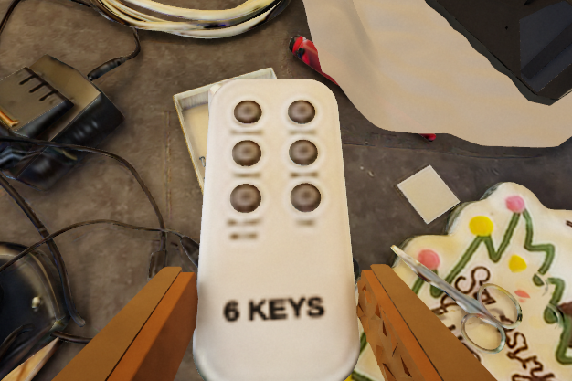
Prompt: how do i move the hand so it points straight at the crumpled sheet located at (347, 16), left/right and up/down
(1) right: 0.047 meters, down: 0.106 meters (2) left: 0.047 meters, up: 0.106 meters (3) right: 0.047 meters, up: 0.106 meters (4) left: 0.047 meters, down: 0.106 meters
Response: 3

Prompt: How far ahead of your fingertips is the crumpled sheet located at (347, 16), counting only the way the gripper faces?
(1) 0.328 meters (2) 0.159 meters
Response: 2

